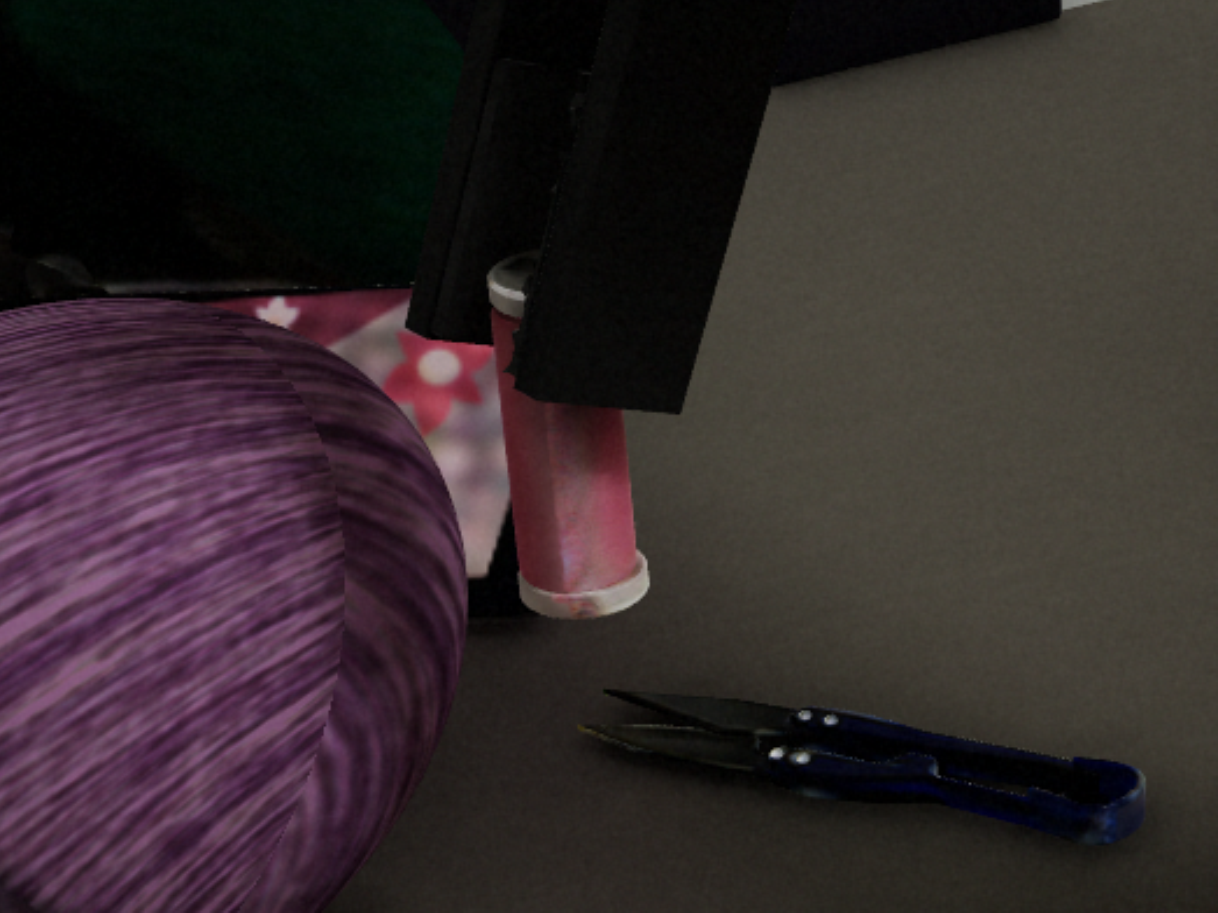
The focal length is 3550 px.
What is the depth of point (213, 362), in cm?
62.2
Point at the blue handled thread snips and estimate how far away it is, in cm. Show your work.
Position in the image: (727, 741)
Edges: (676, 726), (1145, 809)
Apparent size = sqrt((1145 - 676)^2 + (809 - 726)^2) = 476 px
Actual size: about 9.7 cm
Depth = focal length * actual size / apparent size = 3550 * 9.7 / 476 = 72.3 cm
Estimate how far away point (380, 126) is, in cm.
81.0
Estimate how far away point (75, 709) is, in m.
0.566
